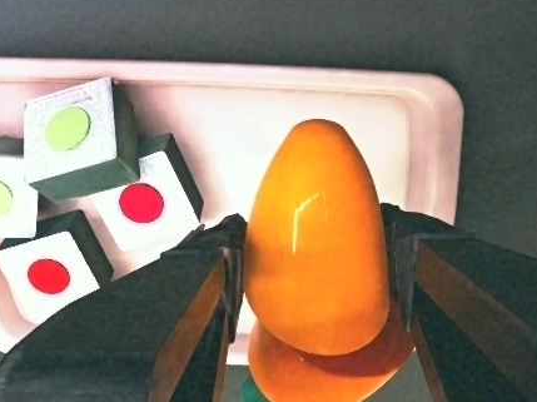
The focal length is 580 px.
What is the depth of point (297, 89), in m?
0.23
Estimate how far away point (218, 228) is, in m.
0.14
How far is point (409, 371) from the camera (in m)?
0.30
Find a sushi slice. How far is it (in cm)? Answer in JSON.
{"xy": [94, 143], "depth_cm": 21.2}
